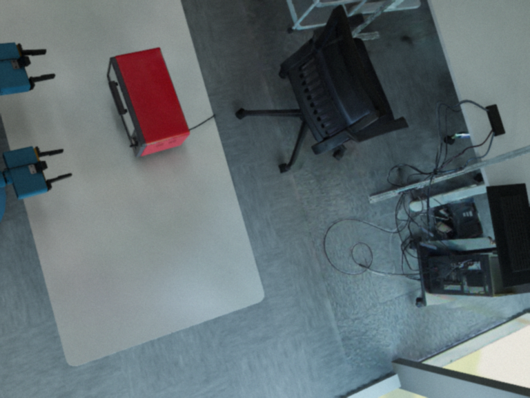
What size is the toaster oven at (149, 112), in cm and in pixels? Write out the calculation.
True size ≈ 35.6 cm
Opposite edges: (129, 53), (163, 149)
Size in pixels = √((163 - 129)² + (149 - 53)²) = 102 px
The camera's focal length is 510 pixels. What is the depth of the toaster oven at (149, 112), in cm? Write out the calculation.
Depth = focal length · true size / size in pixels = 510 · 35.6 / 102 = 178.0 cm
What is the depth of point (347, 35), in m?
1.936
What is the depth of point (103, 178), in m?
1.877
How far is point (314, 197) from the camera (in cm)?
299.9
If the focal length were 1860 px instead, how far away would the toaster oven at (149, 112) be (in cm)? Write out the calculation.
Depth = focal length · true size / size in pixels = 1860 · 35.6 / 102 = 649.2 cm
